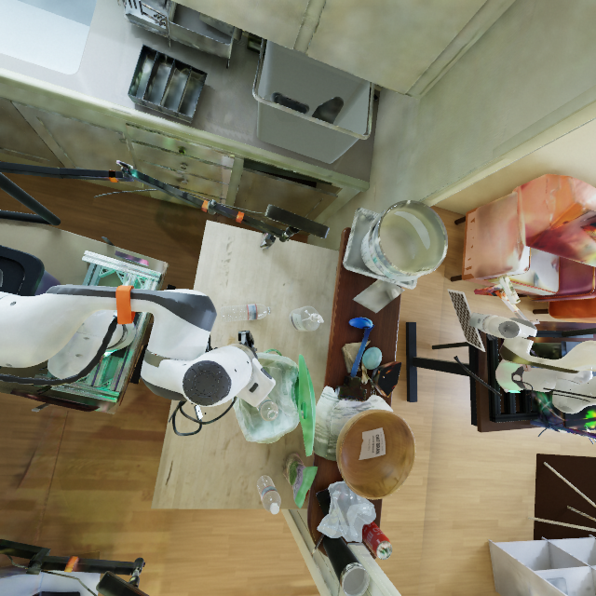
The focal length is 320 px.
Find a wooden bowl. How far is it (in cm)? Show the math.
Position in the image: (368, 467)
Endpoints: (376, 409), (376, 498)
Size in pixels = 498 - 409 = 89 px
Physical size ≈ 28.7 cm
Distance = focal length * physical size / size in pixels = 320 * 28.7 / 89 = 103.2 cm
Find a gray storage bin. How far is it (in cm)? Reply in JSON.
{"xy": [289, 98], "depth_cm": 124.4}
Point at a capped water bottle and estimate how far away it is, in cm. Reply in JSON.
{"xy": [264, 486], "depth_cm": 113.1}
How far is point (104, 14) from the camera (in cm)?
121.9
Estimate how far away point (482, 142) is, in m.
0.855
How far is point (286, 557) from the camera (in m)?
2.077
